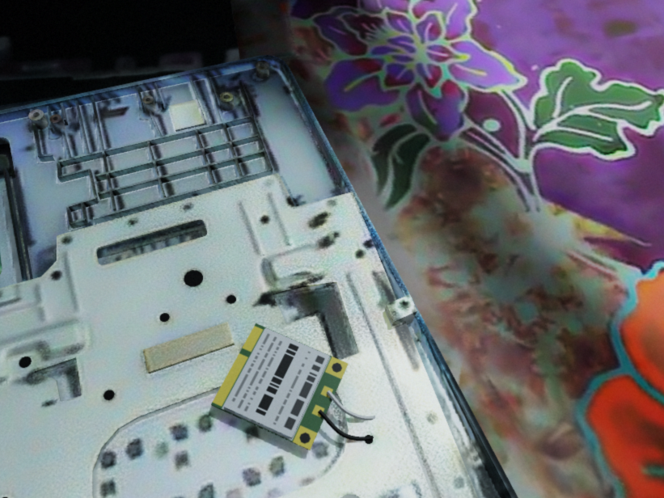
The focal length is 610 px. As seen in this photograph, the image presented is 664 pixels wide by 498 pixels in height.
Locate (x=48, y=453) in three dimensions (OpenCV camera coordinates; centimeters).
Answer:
(-7.5, 5.4, 16.1)

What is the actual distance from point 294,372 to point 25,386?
74 millimetres

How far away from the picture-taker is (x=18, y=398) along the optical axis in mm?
168

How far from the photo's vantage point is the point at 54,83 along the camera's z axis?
0.837 feet

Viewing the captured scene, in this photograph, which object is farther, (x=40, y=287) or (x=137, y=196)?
(x=137, y=196)

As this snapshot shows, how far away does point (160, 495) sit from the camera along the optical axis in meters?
0.160

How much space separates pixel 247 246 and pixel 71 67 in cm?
12.9

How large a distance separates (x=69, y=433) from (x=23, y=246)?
0.237 ft

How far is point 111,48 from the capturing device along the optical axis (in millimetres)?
268

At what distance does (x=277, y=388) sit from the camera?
0.171 meters

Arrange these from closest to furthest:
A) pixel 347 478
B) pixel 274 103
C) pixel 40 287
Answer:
pixel 347 478 < pixel 40 287 < pixel 274 103

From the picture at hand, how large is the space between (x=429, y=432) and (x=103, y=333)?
98mm

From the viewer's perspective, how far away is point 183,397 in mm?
171

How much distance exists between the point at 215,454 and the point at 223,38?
0.616 ft

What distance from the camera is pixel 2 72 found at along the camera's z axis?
256mm

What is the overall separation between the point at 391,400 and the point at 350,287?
0.124 feet

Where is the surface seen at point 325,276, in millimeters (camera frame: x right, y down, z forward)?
(-2, 9, 194)

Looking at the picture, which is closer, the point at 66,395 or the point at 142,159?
the point at 66,395

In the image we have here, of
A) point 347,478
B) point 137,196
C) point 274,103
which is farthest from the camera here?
point 274,103

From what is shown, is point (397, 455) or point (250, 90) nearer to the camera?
point (397, 455)

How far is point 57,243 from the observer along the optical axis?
19.3 centimetres

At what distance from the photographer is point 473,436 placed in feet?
0.578

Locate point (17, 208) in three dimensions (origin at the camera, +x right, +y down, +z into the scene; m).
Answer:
(-0.108, -0.014, 0.212)
